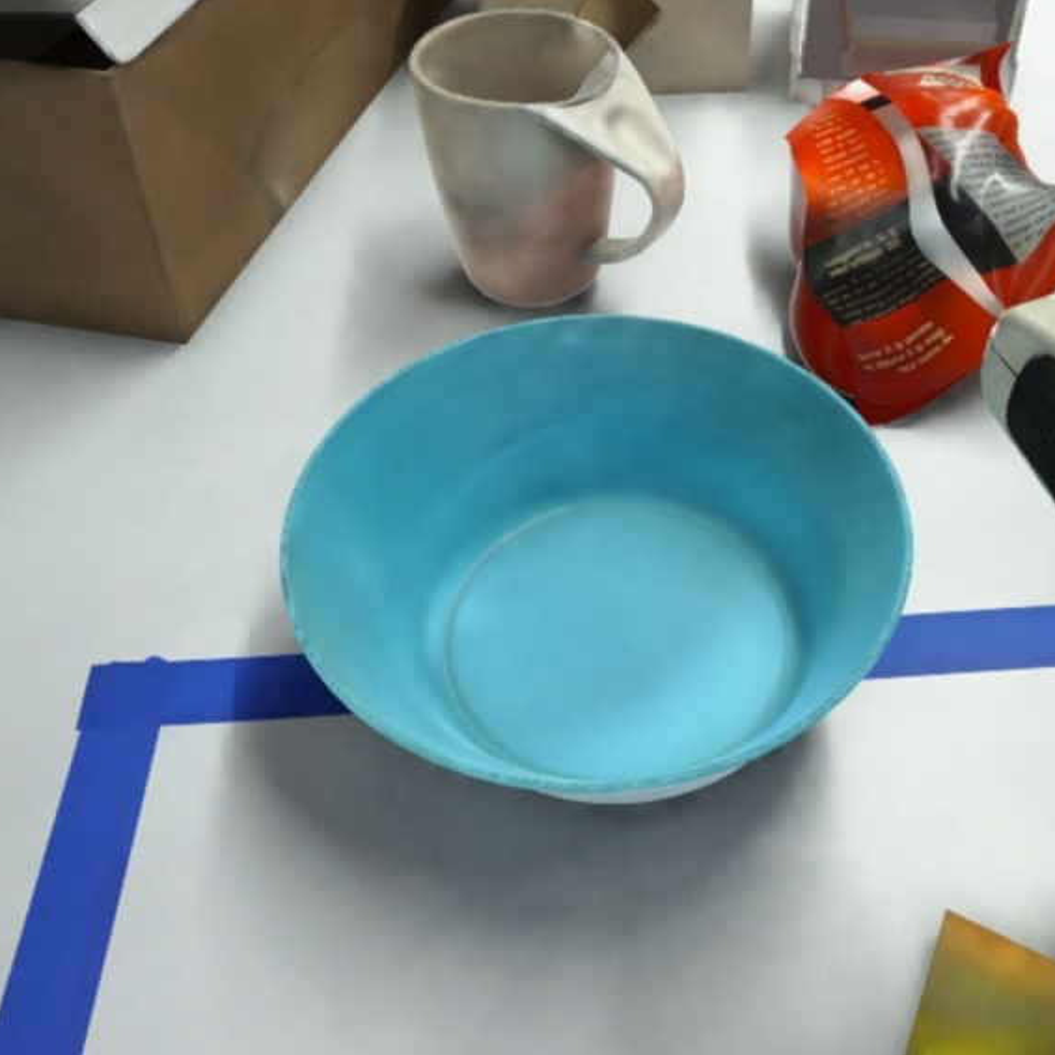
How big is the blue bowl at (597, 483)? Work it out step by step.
Real span ≈ 17.5 cm
Edges: (294, 484), (898, 622)
Span in the image = √((898 - 294)² + (622 - 484)²) = 620 px
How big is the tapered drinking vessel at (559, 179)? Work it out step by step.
Real span ≈ 11.7 cm
Edges: (503, 9), (593, 279)
Span in the image = √((593 - 503)² + (279 - 9)²) = 285 px
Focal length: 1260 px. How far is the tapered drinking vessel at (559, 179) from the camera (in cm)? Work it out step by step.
Distance = focal length · real span / span in the image = 1260 · 11.7 / 285 = 51.7 cm
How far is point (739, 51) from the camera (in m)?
0.662
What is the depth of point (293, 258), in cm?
56.4
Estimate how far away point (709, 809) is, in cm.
36.0
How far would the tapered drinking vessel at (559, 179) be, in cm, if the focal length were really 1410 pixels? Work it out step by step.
Distance = focal length · real span / span in the image = 1410 · 11.7 / 285 = 57.9 cm
